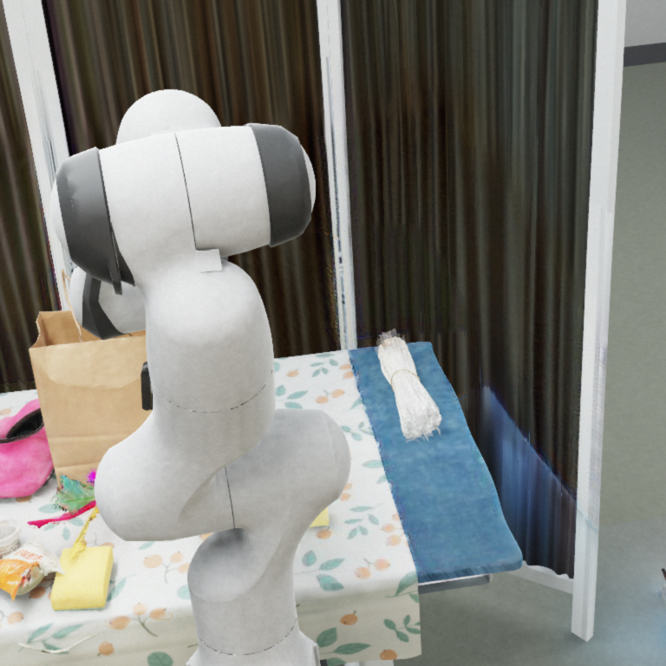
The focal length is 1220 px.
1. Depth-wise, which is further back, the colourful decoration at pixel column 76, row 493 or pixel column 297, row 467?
colourful decoration at pixel column 76, row 493
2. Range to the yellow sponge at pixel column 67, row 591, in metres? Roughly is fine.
1.6
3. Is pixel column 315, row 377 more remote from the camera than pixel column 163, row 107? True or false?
True
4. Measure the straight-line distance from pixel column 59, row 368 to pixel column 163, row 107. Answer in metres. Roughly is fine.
0.7
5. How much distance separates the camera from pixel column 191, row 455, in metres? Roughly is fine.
1.1
